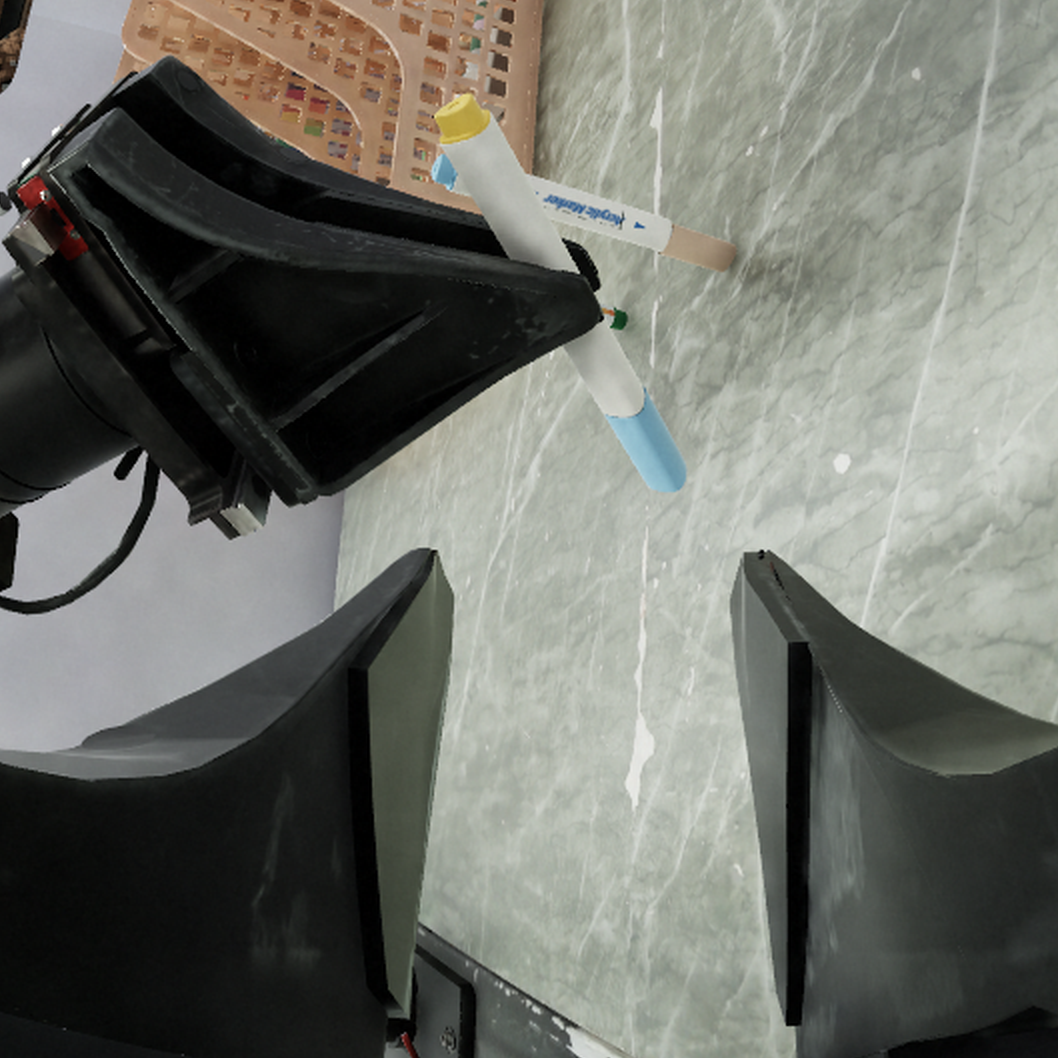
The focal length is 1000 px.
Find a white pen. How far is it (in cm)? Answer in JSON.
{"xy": [521, 223], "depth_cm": 22.3}
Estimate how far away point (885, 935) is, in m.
0.07
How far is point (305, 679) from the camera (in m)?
0.09
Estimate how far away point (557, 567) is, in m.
0.47
